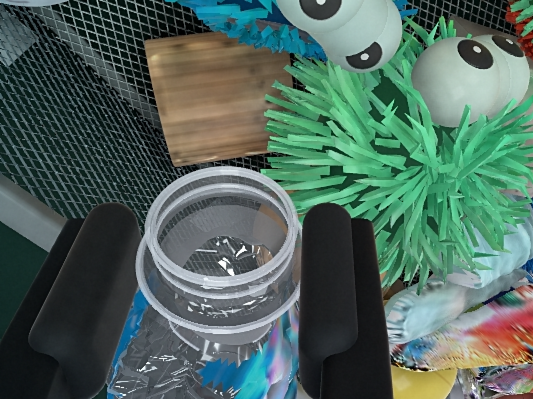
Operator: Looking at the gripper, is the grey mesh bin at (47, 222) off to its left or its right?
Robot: left
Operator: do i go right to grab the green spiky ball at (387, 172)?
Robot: yes
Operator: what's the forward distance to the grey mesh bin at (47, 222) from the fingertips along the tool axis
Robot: 0.046 m
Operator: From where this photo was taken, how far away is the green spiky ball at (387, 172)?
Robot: 0.174 m
